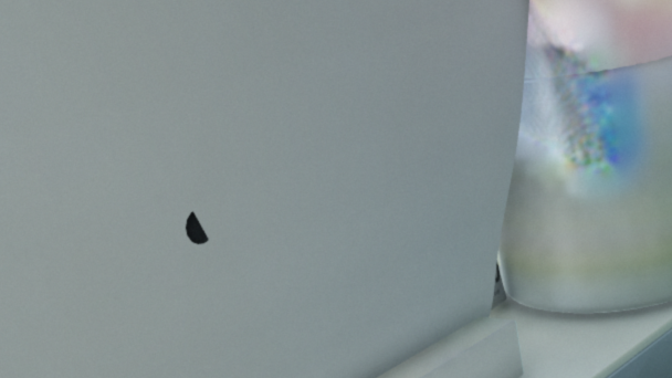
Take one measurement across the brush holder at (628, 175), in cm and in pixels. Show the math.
True size ≈ 10.8 cm
Edges: (593, 71), (620, 310)
Apparent size = √((620 − 593)² + (310 − 71)²) = 241 px
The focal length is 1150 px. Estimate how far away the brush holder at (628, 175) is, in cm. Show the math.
Depth = focal length × true size / apparent size = 1150 × 10.8 / 241 = 51.5 cm
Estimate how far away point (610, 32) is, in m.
0.49
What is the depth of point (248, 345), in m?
0.37
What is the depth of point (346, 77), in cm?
40.5
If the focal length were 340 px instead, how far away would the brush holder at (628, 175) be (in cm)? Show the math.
Depth = focal length × true size / apparent size = 340 × 10.8 / 241 = 15.2 cm
